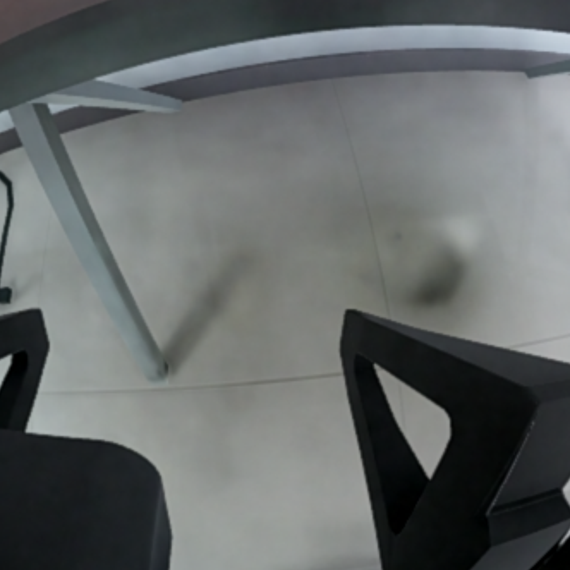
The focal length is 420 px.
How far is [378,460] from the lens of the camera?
9.2 centimetres

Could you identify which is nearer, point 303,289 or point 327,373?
point 327,373

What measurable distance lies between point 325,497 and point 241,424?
215mm

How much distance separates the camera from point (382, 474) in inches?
3.52

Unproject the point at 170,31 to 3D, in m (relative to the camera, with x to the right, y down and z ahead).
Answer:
(-0.030, -0.071, 0.098)

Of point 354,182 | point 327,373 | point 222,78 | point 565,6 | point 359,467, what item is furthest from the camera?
point 222,78

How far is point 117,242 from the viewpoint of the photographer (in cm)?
93.1

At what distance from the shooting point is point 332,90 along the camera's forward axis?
104.4cm

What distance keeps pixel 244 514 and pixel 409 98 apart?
3.486 ft

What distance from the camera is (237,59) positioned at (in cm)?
97.6

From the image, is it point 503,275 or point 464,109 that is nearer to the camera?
point 503,275

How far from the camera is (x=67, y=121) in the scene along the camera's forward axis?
1047 millimetres

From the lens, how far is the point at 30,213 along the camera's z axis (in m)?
0.993

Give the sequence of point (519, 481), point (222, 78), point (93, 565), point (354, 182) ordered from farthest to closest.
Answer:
point (222, 78)
point (354, 182)
point (519, 481)
point (93, 565)

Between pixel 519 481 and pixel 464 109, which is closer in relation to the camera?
pixel 519 481

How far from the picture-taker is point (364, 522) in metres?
0.686

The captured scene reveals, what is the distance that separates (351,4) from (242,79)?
105.6cm

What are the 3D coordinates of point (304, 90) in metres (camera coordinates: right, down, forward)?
(0.065, -0.528, 1.052)

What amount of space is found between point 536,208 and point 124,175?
104.0cm

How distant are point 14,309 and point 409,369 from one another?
42.38 inches

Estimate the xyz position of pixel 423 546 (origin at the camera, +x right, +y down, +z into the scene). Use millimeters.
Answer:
(28, 49, 66)

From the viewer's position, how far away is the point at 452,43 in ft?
3.171

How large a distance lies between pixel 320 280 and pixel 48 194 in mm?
547
